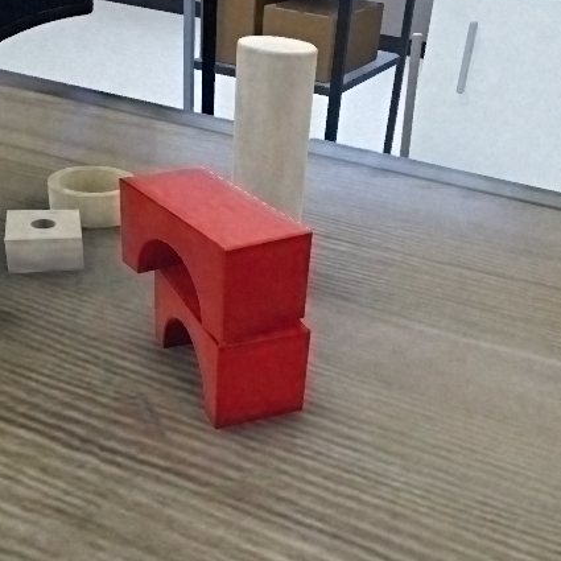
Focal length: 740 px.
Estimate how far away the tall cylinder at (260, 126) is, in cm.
27.3
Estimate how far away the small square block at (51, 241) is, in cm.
27.3
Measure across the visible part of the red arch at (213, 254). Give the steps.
True size ≈ 6.7 cm
Endpoints: (120, 201), (304, 307)
Apparent size = √((304 − 120)² + (307 − 201)²) = 212 px
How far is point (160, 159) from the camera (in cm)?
42.4
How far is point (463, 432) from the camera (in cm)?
23.6
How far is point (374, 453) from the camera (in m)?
0.22
